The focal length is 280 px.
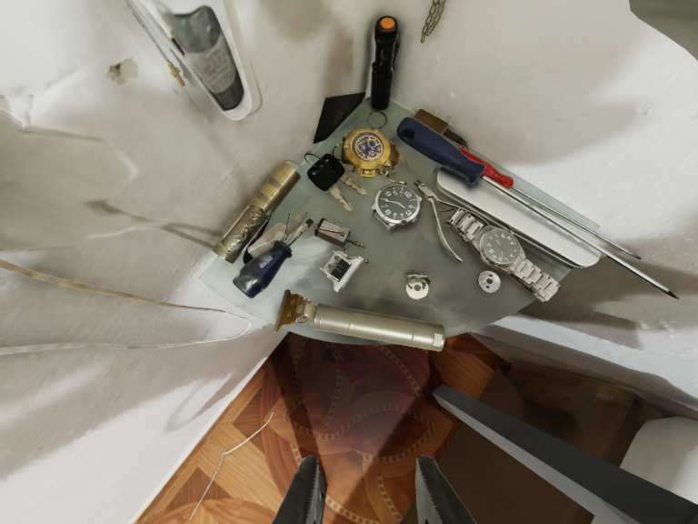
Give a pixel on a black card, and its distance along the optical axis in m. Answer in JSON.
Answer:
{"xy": [333, 115], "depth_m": 0.294}

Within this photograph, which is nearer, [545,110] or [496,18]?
[496,18]

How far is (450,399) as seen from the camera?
0.759 metres

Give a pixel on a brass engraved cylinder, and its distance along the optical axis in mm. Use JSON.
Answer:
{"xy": [270, 196], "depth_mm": 261}

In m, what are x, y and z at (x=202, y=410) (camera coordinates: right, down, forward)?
(-0.337, 0.341, 0.640)

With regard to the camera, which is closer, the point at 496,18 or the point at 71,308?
the point at 71,308

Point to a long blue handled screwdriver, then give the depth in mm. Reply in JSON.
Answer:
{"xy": [442, 146], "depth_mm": 267}

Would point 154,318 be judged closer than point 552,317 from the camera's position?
Yes

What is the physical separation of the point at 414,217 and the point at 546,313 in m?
0.384

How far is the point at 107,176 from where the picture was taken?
0.473 ft

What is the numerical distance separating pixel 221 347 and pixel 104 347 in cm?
28.4

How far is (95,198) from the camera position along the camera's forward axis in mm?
146

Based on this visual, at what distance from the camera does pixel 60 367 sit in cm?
19.7

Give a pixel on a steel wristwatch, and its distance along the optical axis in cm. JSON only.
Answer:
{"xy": [496, 254], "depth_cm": 25.9}

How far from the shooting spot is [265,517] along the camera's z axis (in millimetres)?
832

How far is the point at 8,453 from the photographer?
208 mm

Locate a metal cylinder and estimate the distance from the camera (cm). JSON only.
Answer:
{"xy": [325, 322], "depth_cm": 23.3}

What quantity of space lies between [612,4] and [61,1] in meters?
0.264

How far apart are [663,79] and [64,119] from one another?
0.319 meters

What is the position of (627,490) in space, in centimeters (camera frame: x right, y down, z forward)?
(28.7, 23.6, 28.8)

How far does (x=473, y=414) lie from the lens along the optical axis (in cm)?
61.3

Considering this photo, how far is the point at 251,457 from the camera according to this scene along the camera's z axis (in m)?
0.866

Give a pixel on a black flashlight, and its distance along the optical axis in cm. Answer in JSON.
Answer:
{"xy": [384, 38], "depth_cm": 24.4}
